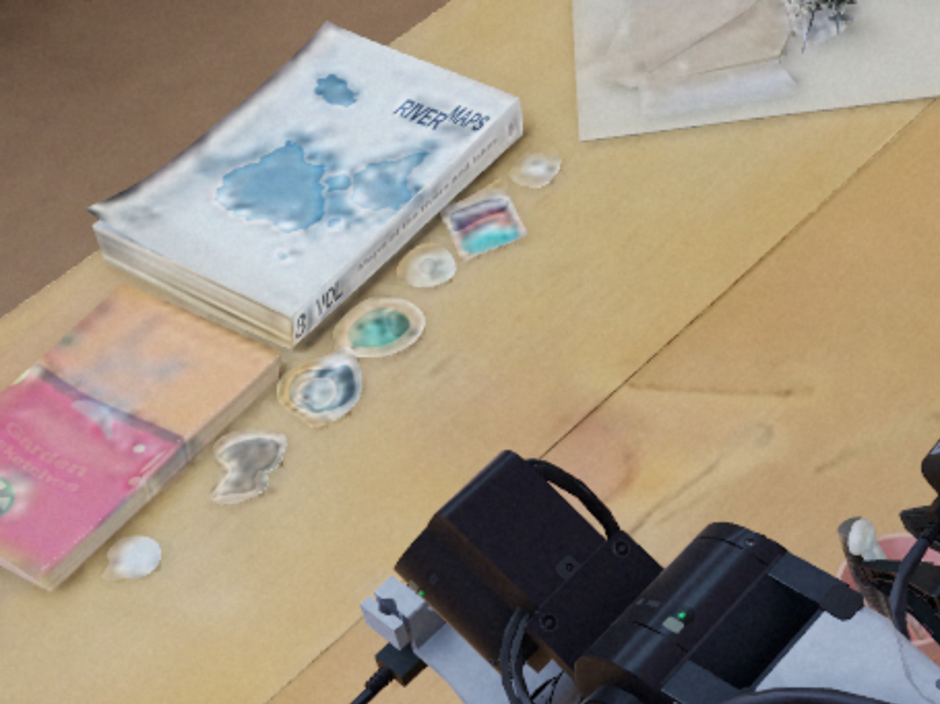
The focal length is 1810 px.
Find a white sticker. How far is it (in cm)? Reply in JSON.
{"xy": [548, 162], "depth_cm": 142.5}
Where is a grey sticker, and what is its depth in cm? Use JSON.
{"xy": [232, 459], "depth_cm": 124.7}
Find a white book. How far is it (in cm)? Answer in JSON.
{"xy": [325, 141], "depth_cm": 142.4}
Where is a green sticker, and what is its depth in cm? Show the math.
Pixel: (383, 318)
Opposite edges: (334, 326), (423, 326)
Span in the image = 423 - 334 = 89 px
Actual span ≈ 6.7 cm
Depth = focal length * actual span / span in the image = 1810 * 6.7 / 89 = 136.3 cm
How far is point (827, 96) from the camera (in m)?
1.440
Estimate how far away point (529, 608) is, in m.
0.616
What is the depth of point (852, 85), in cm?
144.4
